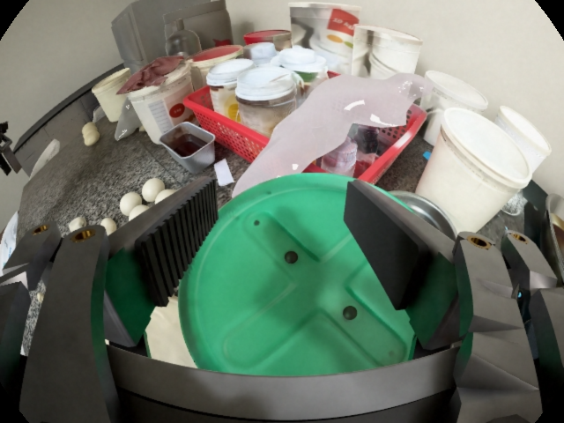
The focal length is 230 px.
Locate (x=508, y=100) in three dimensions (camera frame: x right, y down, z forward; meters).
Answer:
(0.718, -0.354, 0.399)

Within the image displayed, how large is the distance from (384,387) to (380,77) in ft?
2.044

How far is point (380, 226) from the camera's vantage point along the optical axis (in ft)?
0.218

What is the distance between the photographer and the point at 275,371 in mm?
98

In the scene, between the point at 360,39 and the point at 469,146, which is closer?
the point at 469,146

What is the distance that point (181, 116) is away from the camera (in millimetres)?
503

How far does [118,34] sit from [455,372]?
2063 mm

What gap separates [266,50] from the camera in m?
0.459

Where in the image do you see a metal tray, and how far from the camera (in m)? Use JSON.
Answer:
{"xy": [200, 151], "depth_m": 0.417}

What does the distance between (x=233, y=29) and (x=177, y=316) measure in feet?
4.870

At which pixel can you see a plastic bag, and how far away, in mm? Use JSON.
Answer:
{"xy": [373, 98], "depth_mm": 296}

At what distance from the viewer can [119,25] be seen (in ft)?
2.881

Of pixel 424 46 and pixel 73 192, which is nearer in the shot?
pixel 73 192

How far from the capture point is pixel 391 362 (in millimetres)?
95

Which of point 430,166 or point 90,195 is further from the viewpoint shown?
point 90,195

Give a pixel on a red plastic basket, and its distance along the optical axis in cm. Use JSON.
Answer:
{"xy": [249, 133], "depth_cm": 34.3}

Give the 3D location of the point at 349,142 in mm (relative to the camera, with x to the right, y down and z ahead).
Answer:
(93, -96, 296)

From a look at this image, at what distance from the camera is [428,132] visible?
48.1 cm

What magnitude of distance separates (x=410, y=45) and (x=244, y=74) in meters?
0.400

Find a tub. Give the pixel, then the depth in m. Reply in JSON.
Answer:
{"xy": [478, 178], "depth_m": 0.223}

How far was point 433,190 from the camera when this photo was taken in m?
0.316
